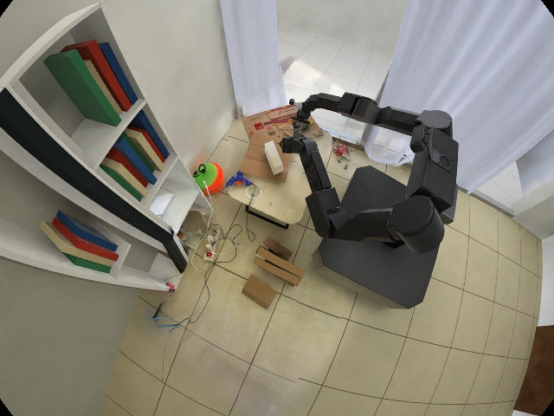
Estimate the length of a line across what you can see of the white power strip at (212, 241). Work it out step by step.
Real size: about 17.5 cm
Edge pixels: (208, 260), (215, 229)
Size in the image = sqrt((215 - 208)^2 + (260 - 229)^2) = 32 px
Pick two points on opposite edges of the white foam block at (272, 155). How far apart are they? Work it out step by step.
Real size: about 16.3 cm
Edge pixels: (267, 142), (279, 172)
Size in the image = sqrt((279 - 267)^2 + (172 - 142)^2) = 32 px
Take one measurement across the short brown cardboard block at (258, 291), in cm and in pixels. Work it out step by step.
Real size: about 16.6 cm
Edge pixels: (245, 282), (272, 301)
Size in the image = sqrt((272 - 245)^2 + (301 - 282)^2) = 33 px
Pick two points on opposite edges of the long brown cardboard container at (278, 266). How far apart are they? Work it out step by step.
Real size: about 24.4 cm
Edge pixels: (256, 255), (301, 278)
Size in the image = sqrt((301 - 256)^2 + (278 - 255)^2) = 51 px
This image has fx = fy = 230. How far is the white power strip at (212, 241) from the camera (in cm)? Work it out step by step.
Distance = focal length * real size / size in the image = 230 * 17.5 / 32 = 125.8 cm
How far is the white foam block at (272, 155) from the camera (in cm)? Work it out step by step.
Distance = focal length * real size / size in the image = 230 * 16.3 / 32 = 117.2 cm
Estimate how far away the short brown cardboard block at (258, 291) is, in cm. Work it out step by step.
Distance = focal length * real size / size in the image = 230 * 16.6 / 33 = 115.7 cm
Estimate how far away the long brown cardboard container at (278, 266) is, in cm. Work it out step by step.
Distance = focal length * real size / size in the image = 230 * 24.4 / 51 = 110.0 cm
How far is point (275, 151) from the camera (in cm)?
111.8
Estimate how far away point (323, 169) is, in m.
0.848
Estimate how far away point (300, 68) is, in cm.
221.3
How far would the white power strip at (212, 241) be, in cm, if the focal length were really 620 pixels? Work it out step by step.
Distance = focal length * real size / size in the image = 620 * 17.5 / 32 = 339.1 cm
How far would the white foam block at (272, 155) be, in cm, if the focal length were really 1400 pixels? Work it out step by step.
Distance = focal length * real size / size in the image = 1400 * 16.3 / 32 = 713.1 cm
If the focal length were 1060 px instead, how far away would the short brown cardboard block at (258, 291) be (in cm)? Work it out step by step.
Distance = focal length * real size / size in the image = 1060 * 16.6 / 33 = 533.2 cm
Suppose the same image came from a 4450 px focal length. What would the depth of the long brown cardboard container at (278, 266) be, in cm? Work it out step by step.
Distance = focal length * real size / size in the image = 4450 * 24.4 / 51 = 2129.0 cm
